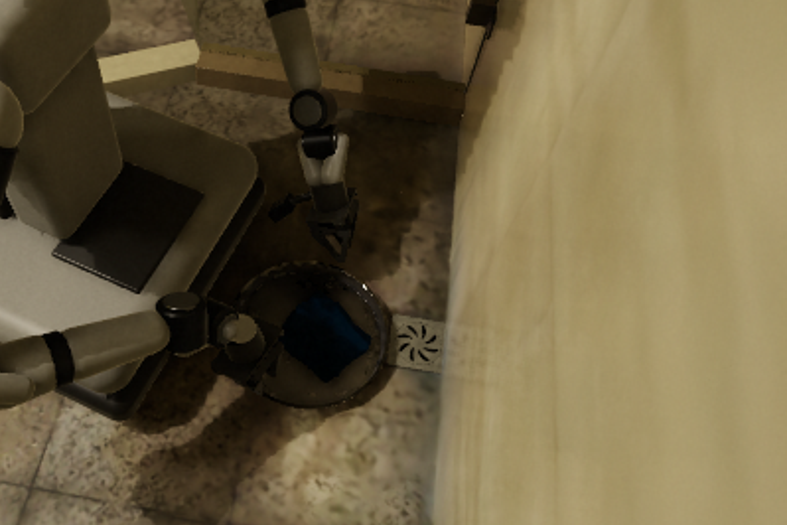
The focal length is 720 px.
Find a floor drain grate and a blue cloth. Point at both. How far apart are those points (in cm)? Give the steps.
Floor drain grate: at (421, 350), depth ≈ 122.8 cm
Blue cloth: at (326, 336), depth ≈ 121.7 cm
Offset in the image plane ≈ 16.3 cm
Depth offset = 122.8 - 121.7 = 1.1 cm
Total distance = sqrt(offset in the image plane^2 + depth offset^2) = sqrt(16.3^2 + 1.1^2) = 16.3 cm
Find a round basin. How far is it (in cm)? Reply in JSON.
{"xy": [271, 299], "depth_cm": 125.7}
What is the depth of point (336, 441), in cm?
113.4
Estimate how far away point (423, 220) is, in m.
1.364
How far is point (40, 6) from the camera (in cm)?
74.1
